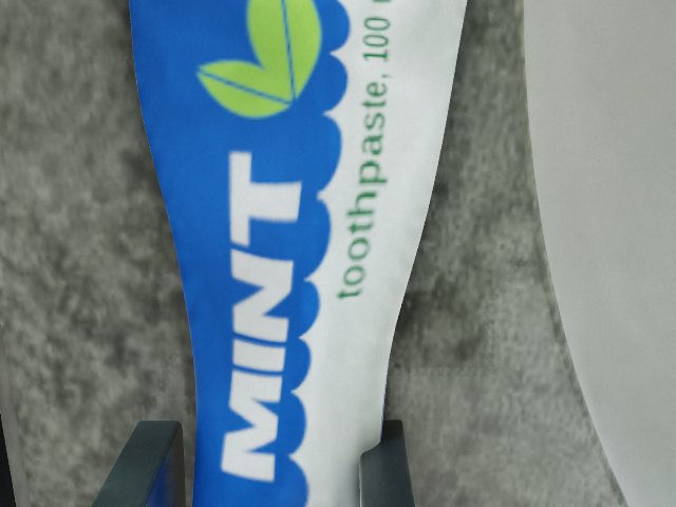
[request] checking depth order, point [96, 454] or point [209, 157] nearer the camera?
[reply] Comparing how far point [96, 454] and point [209, 157] are from the camera, the nearer is point [209, 157].
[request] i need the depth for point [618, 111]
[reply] In camera coordinates, point [618, 111] has a depth of 217 millimeters.
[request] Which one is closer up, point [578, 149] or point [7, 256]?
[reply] For point [578, 149] versus point [7, 256], closer to the camera is point [7, 256].
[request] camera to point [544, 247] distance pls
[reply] Relative to the camera, point [544, 247] sits at a depth of 144 millimeters.
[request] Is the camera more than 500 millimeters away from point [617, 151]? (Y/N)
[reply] N.
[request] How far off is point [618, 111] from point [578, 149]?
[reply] Going straight from point [578, 149] to point [618, 111] covers 25 millimeters.
